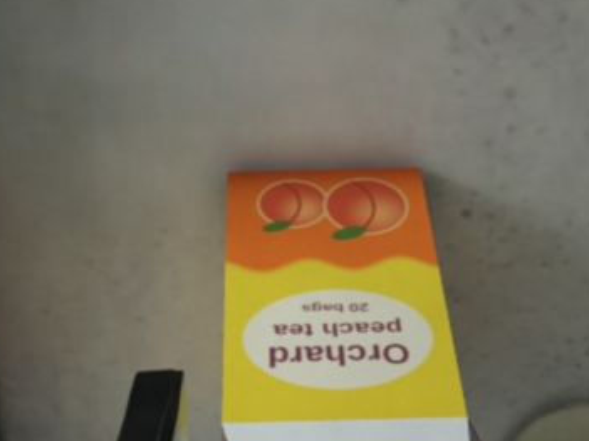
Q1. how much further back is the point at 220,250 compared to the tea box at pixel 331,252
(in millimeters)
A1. By about 55 mm.

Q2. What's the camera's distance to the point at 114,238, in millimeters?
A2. The depth is 372 mm.

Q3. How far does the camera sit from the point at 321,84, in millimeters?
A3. 329 mm from the camera.

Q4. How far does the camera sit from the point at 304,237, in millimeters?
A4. Approximately 328 mm.

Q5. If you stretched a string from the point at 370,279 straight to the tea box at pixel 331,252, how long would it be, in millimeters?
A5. Estimated: 16 mm.

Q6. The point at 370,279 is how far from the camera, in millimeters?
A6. 314 mm, roughly.

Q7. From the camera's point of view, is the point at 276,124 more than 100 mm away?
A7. yes

